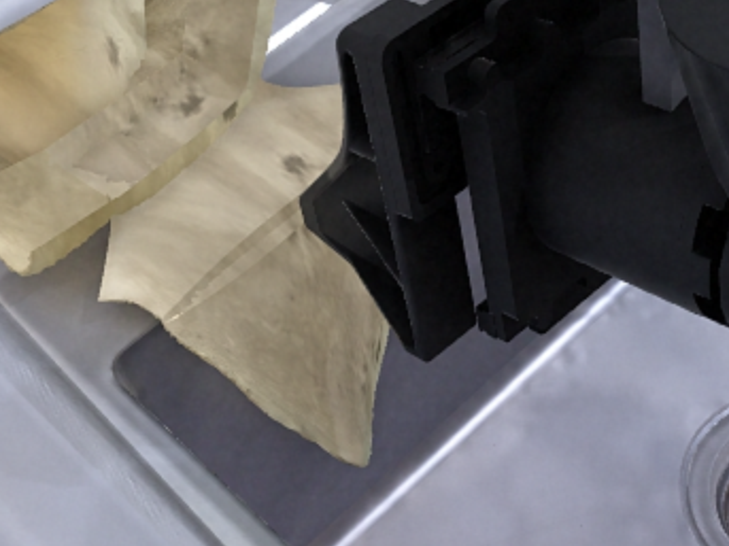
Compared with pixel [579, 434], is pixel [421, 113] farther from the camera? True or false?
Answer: false
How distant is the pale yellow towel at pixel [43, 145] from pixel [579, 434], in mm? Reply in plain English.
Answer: Estimated: 303 mm.
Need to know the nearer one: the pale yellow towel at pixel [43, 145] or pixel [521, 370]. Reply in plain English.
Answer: The pale yellow towel at pixel [43, 145], by the look of it.
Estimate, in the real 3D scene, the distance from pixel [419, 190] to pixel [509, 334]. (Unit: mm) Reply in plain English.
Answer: It's about 51 mm.
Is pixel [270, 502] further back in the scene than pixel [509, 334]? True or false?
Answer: true
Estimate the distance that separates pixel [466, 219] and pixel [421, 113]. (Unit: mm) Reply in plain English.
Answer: Looks like 244 mm.
